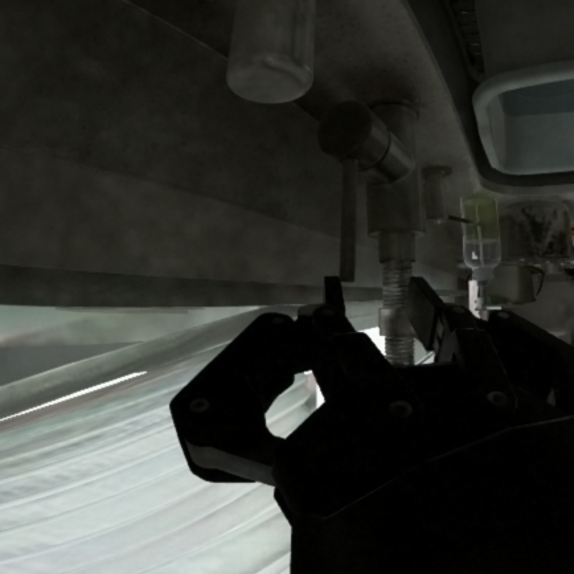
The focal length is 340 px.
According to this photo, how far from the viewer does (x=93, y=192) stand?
143 mm

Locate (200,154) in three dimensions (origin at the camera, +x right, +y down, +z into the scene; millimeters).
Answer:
(-54, -80, 195)

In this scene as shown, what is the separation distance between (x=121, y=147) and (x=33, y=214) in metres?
0.06

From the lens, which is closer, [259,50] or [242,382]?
[242,382]

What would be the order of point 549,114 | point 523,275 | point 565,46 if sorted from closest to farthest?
point 565,46 < point 549,114 < point 523,275

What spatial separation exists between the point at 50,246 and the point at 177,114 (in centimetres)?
10.6

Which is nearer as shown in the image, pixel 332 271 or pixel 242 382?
pixel 242 382

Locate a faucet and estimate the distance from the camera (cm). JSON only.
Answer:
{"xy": [386, 221], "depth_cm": 25.0}

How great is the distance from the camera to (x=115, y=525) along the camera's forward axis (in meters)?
0.16

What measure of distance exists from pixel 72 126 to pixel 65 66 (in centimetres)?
3.2

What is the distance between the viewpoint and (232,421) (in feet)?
0.25

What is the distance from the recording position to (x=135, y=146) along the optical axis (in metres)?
0.16

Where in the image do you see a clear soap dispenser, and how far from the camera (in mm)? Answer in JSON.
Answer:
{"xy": [483, 247], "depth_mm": 475}

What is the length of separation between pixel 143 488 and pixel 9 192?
0.19 m

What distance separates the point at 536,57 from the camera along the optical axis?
0.727 feet

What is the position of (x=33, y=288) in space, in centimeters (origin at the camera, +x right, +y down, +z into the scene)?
(-9.2, 0.2, 10.1)

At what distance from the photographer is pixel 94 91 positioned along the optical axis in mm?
134

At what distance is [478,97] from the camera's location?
0.28 metres

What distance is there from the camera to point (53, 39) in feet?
0.36
